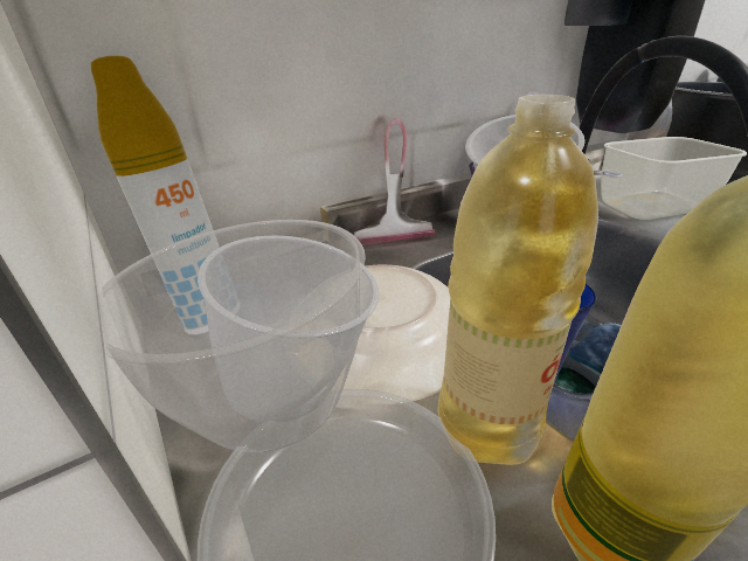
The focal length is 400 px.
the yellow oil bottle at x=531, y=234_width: 2.8 inches
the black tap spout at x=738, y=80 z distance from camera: 15.1 inches
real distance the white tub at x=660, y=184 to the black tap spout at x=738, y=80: 8.6 inches
